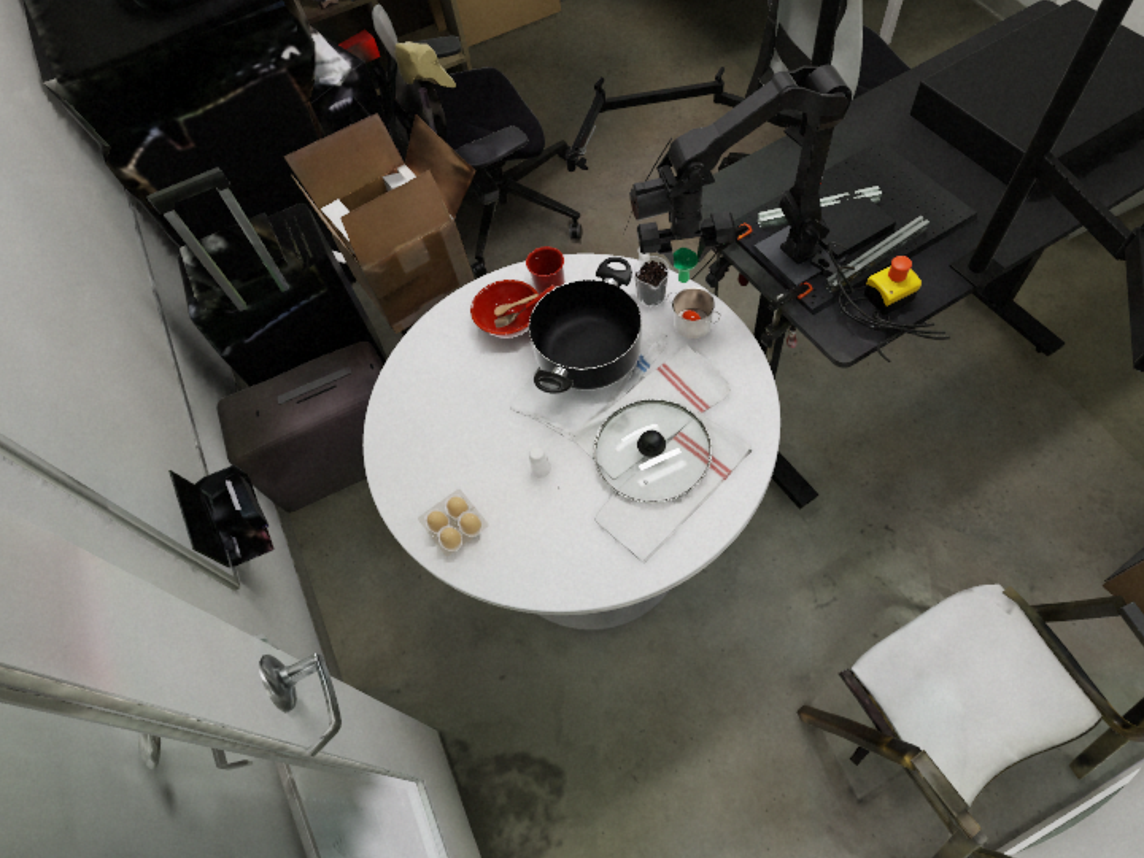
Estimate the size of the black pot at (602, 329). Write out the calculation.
True size ≈ 24.7 cm
Edge pixels: (529, 330), (641, 319)
Size in the image = √((641 - 529)² + (330 - 319)²) = 113 px
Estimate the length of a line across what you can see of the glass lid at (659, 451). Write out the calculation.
True size ≈ 24.4 cm
Edge pixels: (592, 451), (711, 451)
Size in the image = 711 - 592 = 119 px
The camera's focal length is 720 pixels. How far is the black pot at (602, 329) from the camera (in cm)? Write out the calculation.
Distance = focal length × true size / size in the image = 720 × 24.7 / 113 = 157.4 cm
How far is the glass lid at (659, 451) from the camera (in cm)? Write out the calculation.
Distance = focal length × true size / size in the image = 720 × 24.4 / 119 = 147.6 cm
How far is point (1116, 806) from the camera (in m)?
1.335
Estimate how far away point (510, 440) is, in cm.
153.9
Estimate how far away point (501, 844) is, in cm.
182.2
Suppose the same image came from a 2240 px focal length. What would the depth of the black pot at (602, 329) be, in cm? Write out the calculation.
Distance = focal length × true size / size in the image = 2240 × 24.7 / 113 = 489.6 cm
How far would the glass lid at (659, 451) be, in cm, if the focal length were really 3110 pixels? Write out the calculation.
Distance = focal length × true size / size in the image = 3110 × 24.4 / 119 = 637.7 cm
